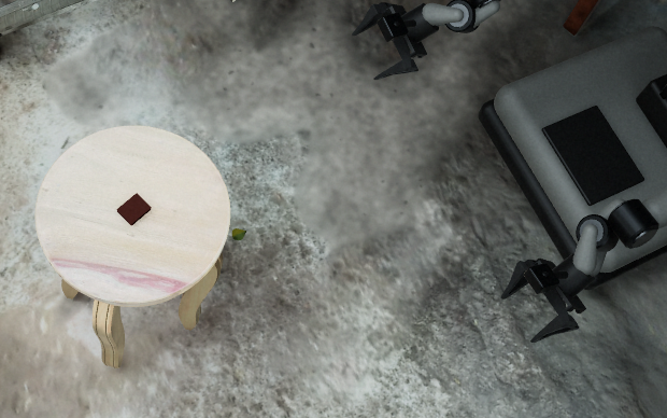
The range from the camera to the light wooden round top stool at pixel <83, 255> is 1.65 metres.
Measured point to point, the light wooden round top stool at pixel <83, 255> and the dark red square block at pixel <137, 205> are 0.12 metres apart.
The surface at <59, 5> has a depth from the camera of 2.25 metres.
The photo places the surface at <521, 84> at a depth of 2.28 metres.
